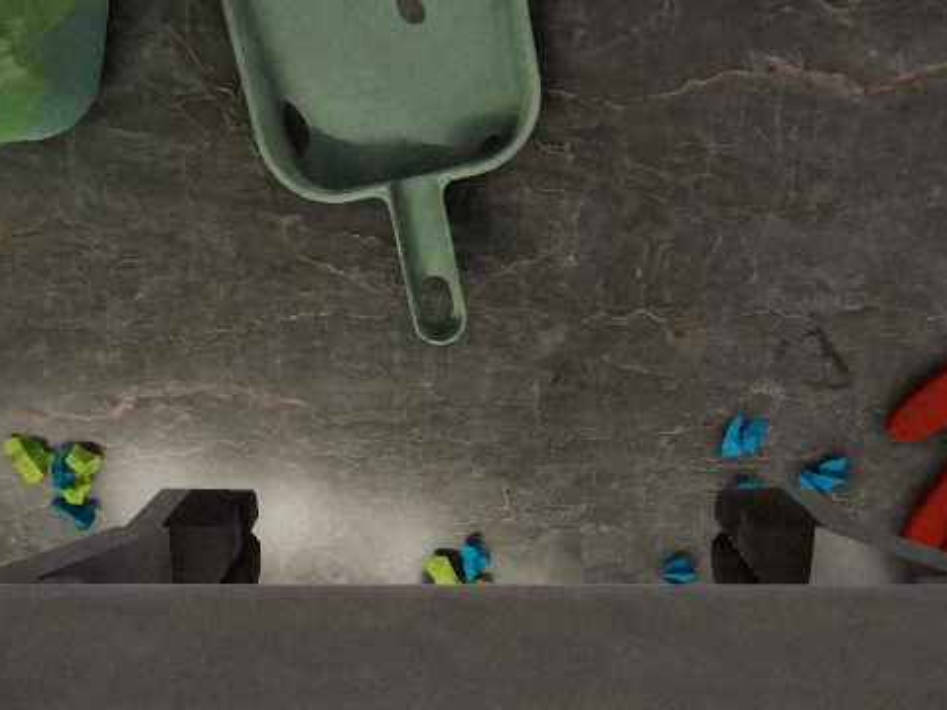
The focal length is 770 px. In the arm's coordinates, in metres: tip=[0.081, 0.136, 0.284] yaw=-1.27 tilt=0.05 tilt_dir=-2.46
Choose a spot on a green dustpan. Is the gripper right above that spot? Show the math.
Green dustpan: pixel (456, 93)
Going straight down, the gripper lands at: (456, 278)
Gap right in the image ≈ 0.001 m
Gap up in the image ≈ 0.088 m
Image right, in the arm's axes = (cos(yaw), sin(yaw)) = (cos(-1.27), sin(-1.27)) = (0.296, -0.955)
Image up, in the arm's axes = (-sin(yaw), cos(yaw)) = (0.955, 0.296)
Move = gap right × image right + gap up × image up = 0.001 × (0.296, -0.955) + 0.088 × (0.955, 0.296) = (0.084, 0.025) m
New position = tip + move = (0.081, 0.136) + (0.084, 0.025) = (0.165, 0.161) m
Distance to move = √(0.084² + 0.025²) = 0.088 m
Lined up (within 0.02 m)? 0.088 ≥ 0.02, so no
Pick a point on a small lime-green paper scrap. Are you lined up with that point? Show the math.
Small lime-green paper scrap: pixel (24, 458)
Going straight down, the gripper lands at: (456, 278)
Gap right in the image ≈ -0.239 m
Gap up in the image ≈ -0.106 m
Image right, in the arm's axes = (cos(yaw), sin(yaw)) = (cos(-1.27), sin(-1.27)) = (0.296, -0.955)
Image up, in the arm's axes = (-sin(yaw), cos(yaw)) = (0.955, 0.296)
Move = gap right × image right + gap up × image up = -0.239 × (0.296, -0.955) + (-0.106) × (0.955, 0.296) = (-0.172, 0.197) m
New position = tip + move = (0.081, 0.136) + (-0.172, 0.197) = (-0.091, 0.333) m
Distance to move = √((-0.172)² + 0.197²) = 0.262 m
Lined up (within 0.02 m)? 0.262 ≥ 0.02, so no
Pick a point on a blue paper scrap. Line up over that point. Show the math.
Blue paper scrap: pixel (831, 472)
Going straight down, the gripper lands at: (456, 278)
Gap right in the image ≈ 0.218 m
Gap up in the image ≈ -0.119 m
Image right, in the arm's axes = (cos(yaw), sin(yaw)) = (cos(-1.27), sin(-1.27)) = (0.296, -0.955)
Image up, in the arm's axes = (-sin(yaw), cos(yaw)) = (0.955, 0.296)
Move = gap right × image right + gap up × image up = 0.218 × (0.296, -0.955) + (-0.119) × (0.955, 0.296) = (-0.049, -0.243) m
New position = tip + move = (0.081, 0.136) + (-0.049, -0.243) = (0.032, -0.107) m
Distance to move = √((-0.049)² + (-0.243)²) = 0.248 m
Already lined up (within 0.02 m)? 0.248 ≥ 0.02, so no
